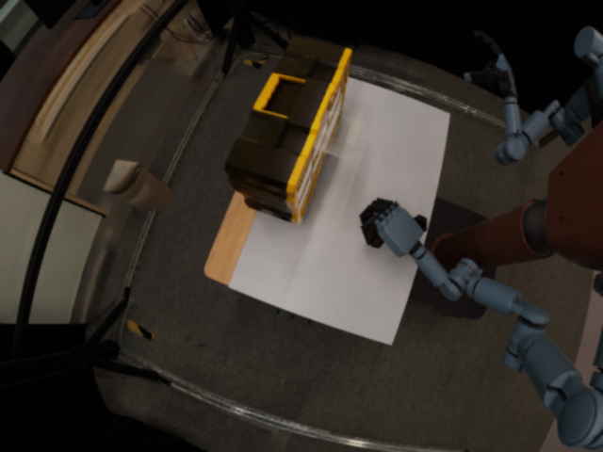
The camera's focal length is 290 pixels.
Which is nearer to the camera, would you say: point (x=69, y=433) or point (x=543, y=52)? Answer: point (x=69, y=433)
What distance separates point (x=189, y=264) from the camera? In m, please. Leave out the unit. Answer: 1.45
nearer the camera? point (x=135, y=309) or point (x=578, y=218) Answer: point (x=578, y=218)
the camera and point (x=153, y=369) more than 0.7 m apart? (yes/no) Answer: Yes.
